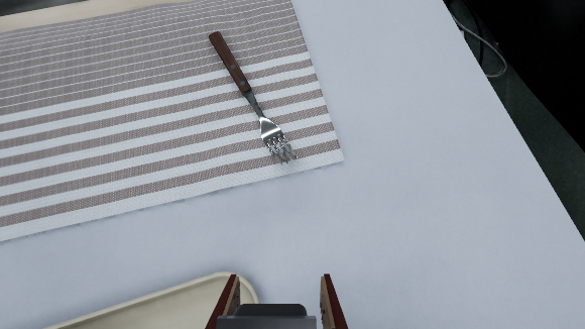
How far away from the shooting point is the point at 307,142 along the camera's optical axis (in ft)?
0.878

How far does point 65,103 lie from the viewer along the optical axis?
28.5cm

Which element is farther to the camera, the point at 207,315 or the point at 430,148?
the point at 430,148

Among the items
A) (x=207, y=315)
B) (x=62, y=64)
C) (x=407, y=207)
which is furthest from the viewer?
(x=62, y=64)

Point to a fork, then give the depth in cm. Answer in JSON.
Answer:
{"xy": [227, 58], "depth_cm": 28.9}

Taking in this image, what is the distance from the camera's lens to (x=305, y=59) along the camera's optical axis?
0.300 metres

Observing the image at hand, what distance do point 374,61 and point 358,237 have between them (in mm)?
216

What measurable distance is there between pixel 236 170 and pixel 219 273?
102 mm

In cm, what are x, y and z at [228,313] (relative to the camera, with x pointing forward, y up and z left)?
(12.3, -7.6, 3.3)

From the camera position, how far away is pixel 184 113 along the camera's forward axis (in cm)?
28.0

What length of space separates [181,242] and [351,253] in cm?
17.1

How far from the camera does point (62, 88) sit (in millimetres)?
291

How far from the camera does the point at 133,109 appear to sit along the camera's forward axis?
282 millimetres

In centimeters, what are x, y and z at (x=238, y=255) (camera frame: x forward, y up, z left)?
(23.7, -9.0, 5.3)

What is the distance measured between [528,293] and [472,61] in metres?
0.258

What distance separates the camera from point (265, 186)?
25.7cm

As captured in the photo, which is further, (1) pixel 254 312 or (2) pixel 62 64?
(2) pixel 62 64

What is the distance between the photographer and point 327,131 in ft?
0.889
